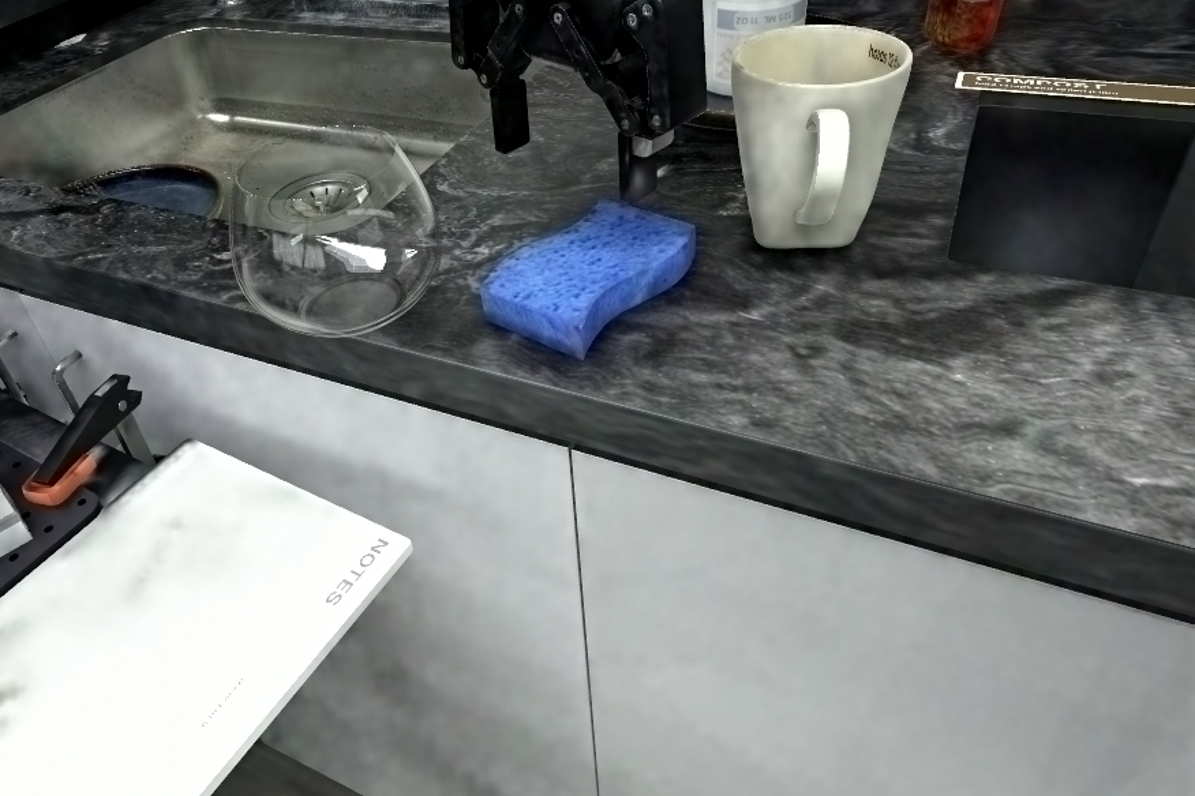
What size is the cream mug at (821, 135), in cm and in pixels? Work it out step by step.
True span ≈ 13.1 cm
Edge pixels: (821, 24), (821, 247)
Span in pixels = 247 - 24 = 223 px
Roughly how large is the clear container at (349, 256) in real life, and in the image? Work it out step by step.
True span ≈ 11.4 cm
Edge pixels: (229, 231), (441, 231)
Span in pixels = 441 - 229 = 212 px
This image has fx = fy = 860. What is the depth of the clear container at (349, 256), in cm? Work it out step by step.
Distance = focal length × true span / span in pixels = 860 × 11.4 / 212 = 46.2 cm
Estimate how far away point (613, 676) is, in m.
0.598
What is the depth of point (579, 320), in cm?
44.7
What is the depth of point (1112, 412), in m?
0.388
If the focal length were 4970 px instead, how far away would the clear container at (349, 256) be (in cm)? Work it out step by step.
Distance = focal length × true span / span in pixels = 4970 × 11.4 / 212 = 267.3 cm
